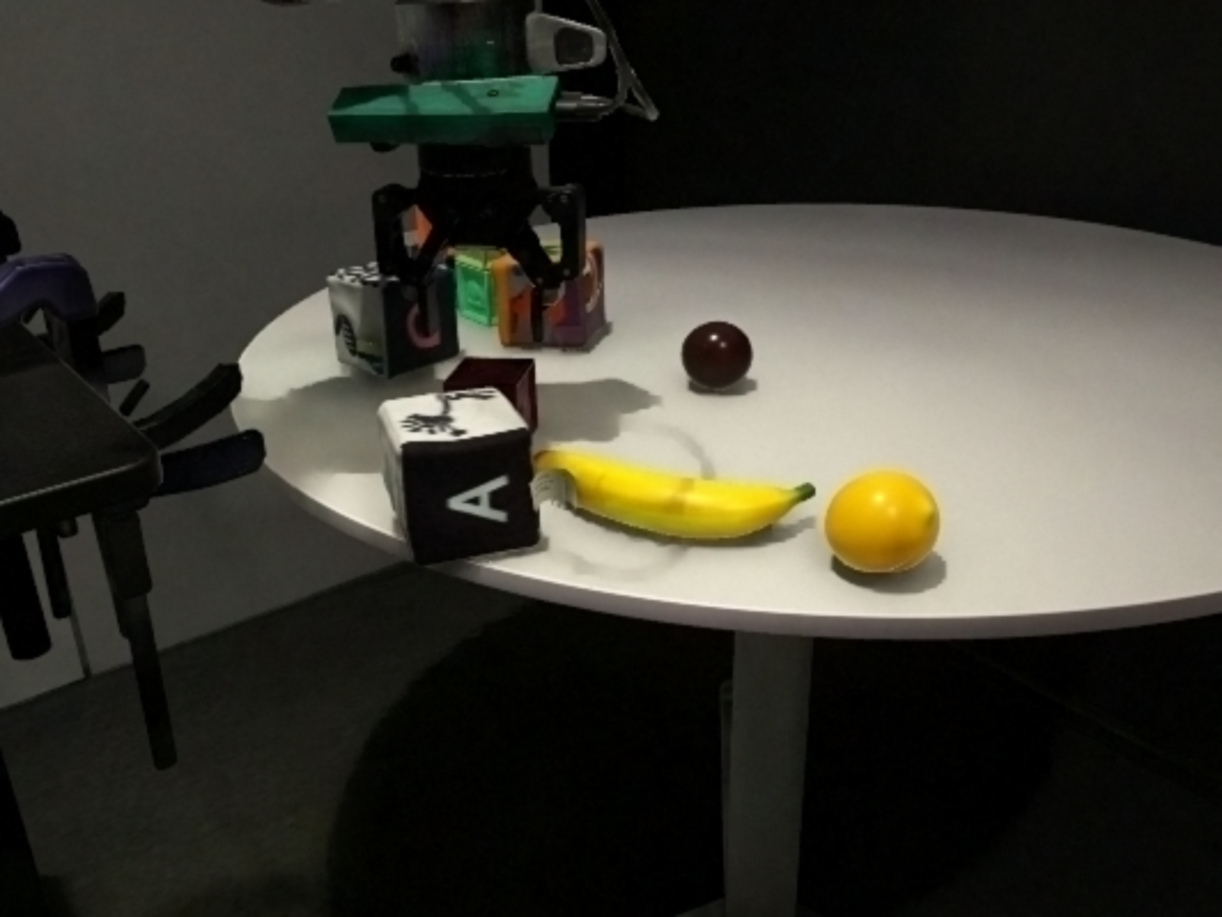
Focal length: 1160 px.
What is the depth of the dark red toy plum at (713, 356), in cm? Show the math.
Real span ~ 5.3 cm
Endpoints: (684, 371), (748, 339)
Span in pixels = sqrt((748 - 684)**2 + (371 - 339)**2) = 72 px
Distance from the camera = focal length * real span / span in pixels = 1160 * 5.3 / 72 = 85.4 cm
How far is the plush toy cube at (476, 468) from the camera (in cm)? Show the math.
Real span ~ 10.1 cm
Endpoints: (463, 391), (492, 553)
Span in pixels = sqrt((492 - 463)**2 + (553 - 391)**2) = 165 px
Distance from the camera = focal length * real span / span in pixels = 1160 * 10.1 / 165 = 71.0 cm
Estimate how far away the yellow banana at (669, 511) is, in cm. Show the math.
Real span ~ 3.5 cm
Endpoints: (666, 535), (674, 475)
Span in pixels = sqrt((674 - 666)**2 + (535 - 475)**2) = 61 px
Distance from the camera = focal length * real span / span in pixels = 1160 * 3.5 / 61 = 66.6 cm
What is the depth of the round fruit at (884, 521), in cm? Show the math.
Real span ~ 5.8 cm
Endpoints: (825, 521), (939, 521)
Span in pixels = 939 - 825 = 114 px
Distance from the camera = focal length * real span / span in pixels = 1160 * 5.8 / 114 = 59.0 cm
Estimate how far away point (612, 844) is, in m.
1.490
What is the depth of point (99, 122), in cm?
163.7
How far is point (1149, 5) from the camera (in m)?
1.294
